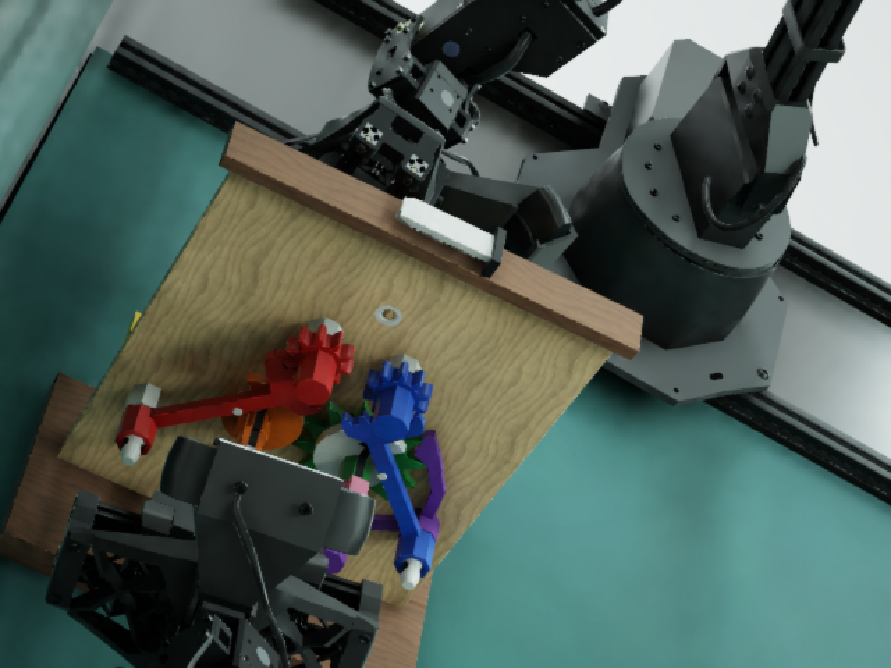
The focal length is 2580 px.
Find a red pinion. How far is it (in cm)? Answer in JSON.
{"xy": [306, 355], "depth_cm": 126.4}
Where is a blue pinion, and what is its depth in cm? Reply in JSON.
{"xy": [387, 398], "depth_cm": 126.8}
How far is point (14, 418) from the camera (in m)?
1.411
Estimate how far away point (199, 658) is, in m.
1.115
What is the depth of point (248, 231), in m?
1.249
